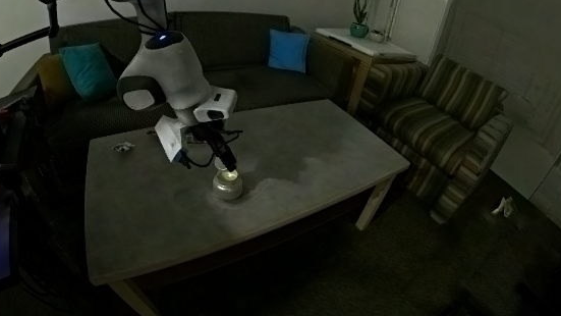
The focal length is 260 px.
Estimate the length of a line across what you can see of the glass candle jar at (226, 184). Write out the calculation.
Real size ≈ 8.0 cm
Edge pixels: (212, 184), (242, 184)
Size in the image = 242 - 212 = 30 px
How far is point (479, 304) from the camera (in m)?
0.876
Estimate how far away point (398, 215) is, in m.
1.329
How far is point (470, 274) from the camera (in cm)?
102.8
